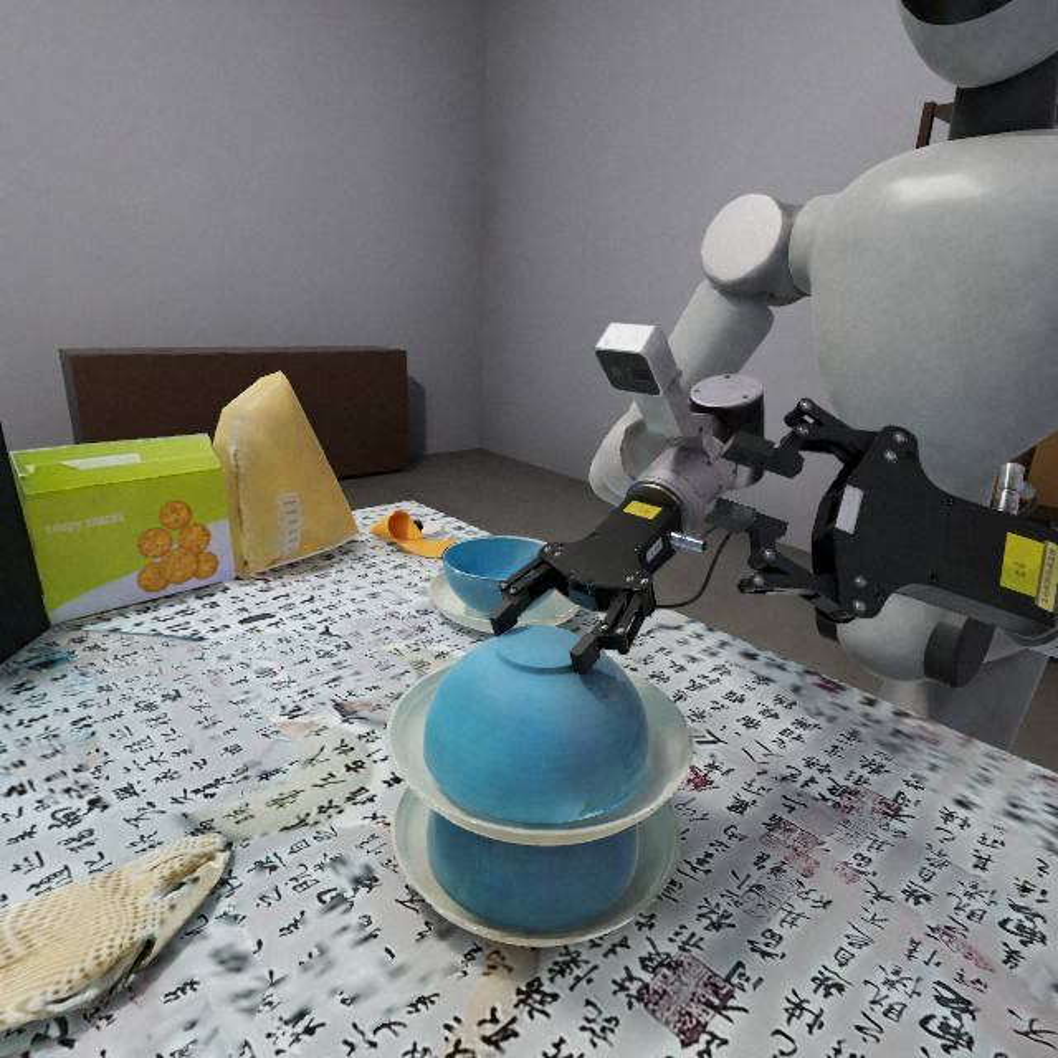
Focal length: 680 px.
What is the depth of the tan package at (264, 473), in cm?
92.1
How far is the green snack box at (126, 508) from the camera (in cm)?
82.2
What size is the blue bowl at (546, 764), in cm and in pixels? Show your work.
Real size ≈ 13.9 cm
Edges: (425, 724), (647, 724)
Size in pixels = 647 - 425 = 222 px
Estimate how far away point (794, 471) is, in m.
0.310
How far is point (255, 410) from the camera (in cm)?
88.9
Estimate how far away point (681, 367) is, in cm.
82.2
